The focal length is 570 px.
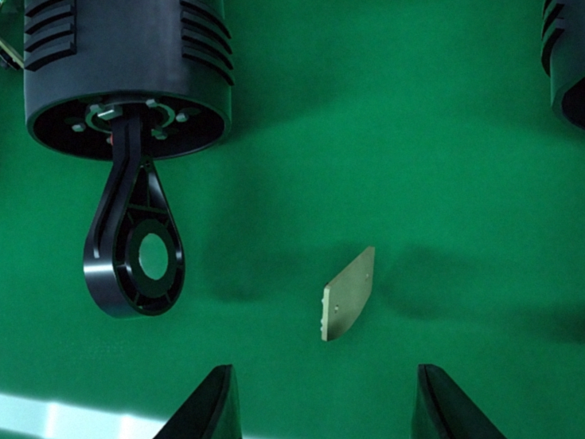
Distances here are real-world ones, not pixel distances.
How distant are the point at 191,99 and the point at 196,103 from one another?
18 mm

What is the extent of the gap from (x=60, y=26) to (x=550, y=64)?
10.9cm

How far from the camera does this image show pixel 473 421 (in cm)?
7.8

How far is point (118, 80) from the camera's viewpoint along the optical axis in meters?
0.133

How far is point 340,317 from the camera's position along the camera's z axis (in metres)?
0.130

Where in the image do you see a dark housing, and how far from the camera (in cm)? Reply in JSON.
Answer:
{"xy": [107, 59], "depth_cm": 13.4}

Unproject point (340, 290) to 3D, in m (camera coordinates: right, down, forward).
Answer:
(0.011, 0.016, 0.126)

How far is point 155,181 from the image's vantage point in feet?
0.519

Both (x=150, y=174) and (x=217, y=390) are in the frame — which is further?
(x=150, y=174)

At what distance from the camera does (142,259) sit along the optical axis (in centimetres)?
14.5

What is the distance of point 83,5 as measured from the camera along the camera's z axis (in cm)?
13.7

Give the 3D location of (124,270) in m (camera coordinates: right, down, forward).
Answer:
(-0.041, 0.013, 0.141)

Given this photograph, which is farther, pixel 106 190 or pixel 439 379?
pixel 106 190

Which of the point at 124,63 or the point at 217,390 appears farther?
the point at 124,63

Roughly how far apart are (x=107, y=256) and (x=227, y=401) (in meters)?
0.064

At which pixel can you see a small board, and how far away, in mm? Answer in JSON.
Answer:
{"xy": [347, 295], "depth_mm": 131}

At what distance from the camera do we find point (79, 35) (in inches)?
5.33

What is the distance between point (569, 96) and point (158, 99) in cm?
9.7

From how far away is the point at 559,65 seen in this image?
10.5cm
